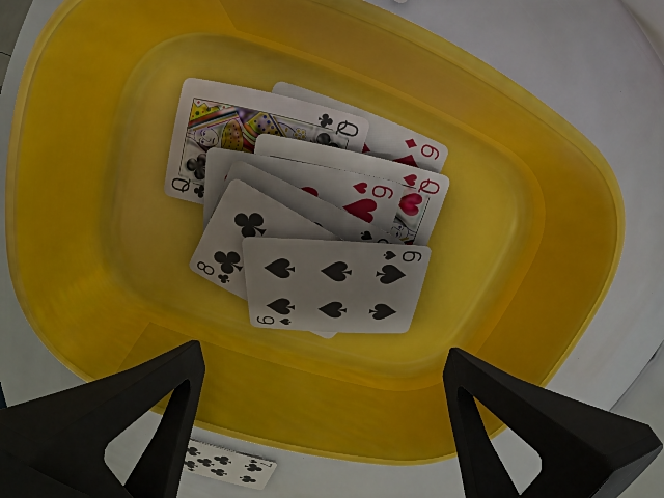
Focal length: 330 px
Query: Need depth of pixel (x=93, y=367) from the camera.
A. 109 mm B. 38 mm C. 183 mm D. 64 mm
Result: A
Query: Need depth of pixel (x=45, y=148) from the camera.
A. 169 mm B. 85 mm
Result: B
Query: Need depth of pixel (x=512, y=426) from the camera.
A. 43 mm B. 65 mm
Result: B
